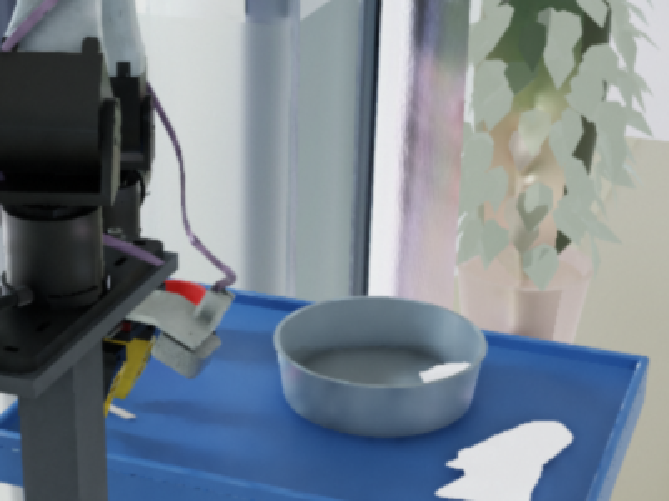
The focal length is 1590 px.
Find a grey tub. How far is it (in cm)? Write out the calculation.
Position in the image: (325, 370)
Edges: (279, 367), (480, 367)
Size in pixels = 480 - 279 = 201 px
Actual size: about 16.5 cm
Depth = focal length * actual size / size in pixels = 1590 * 16.5 / 201 = 130.5 cm
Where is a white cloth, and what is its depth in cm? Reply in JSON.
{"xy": [486, 463], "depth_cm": 123.7}
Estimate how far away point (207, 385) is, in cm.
137.8
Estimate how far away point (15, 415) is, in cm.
131.6
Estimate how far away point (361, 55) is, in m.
2.99
